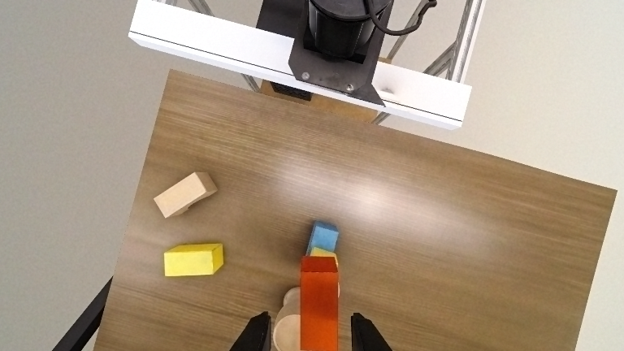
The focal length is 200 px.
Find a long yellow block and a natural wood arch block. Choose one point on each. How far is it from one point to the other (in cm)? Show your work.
Long yellow block: at (174, 262), depth: about 24.3 cm
Natural wood arch block: at (195, 192), depth: about 24.2 cm
Offset in the image plane: about 9.0 cm
Depth offset = 24.3 - 24.2 = 0.1 cm
Total distance = sqrt(offset in the image plane^2 + depth offset^2) = sqrt(9.0^2 + 0.1^2) = 9.0 cm
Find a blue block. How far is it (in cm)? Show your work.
Pixel: (329, 236)
Edge pixels: (310, 237), (335, 244)
Span in the image = sqrt((335 - 310)^2 + (244 - 237)^2) = 26 px
Physical span: about 3.2 cm
Depth = focal length * physical span / span in the image = 200 * 3.2 / 26 = 24.6 cm
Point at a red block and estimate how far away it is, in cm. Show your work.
Pixel: (319, 302)
Edge pixels: (300, 303), (337, 303)
Span in the image = 337 - 300 = 37 px
Physical span: about 2.8 cm
Depth = focal length * physical span / span in the image = 200 * 2.8 / 37 = 15.1 cm
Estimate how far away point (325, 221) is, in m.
0.27
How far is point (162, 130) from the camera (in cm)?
27.2
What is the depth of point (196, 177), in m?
0.24
